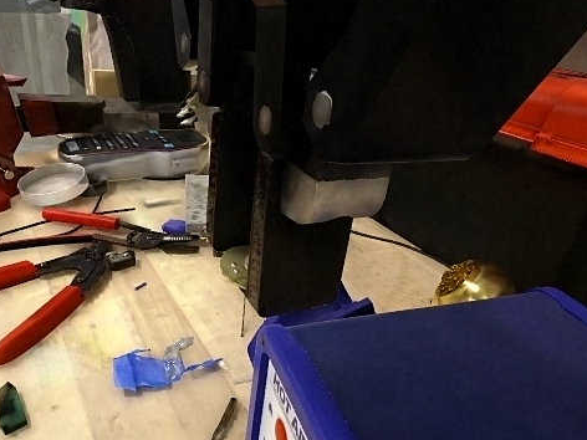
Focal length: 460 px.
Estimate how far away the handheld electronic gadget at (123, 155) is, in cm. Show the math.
True size ≈ 19.9 cm
Opposite edges: (58, 159), (208, 150)
Apparent size = √((208 - 58)² + (159 - 150)²) = 150 px
Distance from the camera = focal length × true size / apparent size = 460 × 19.9 / 150 = 61.0 cm
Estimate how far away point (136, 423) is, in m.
0.290
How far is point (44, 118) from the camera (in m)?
0.589
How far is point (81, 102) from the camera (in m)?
0.611
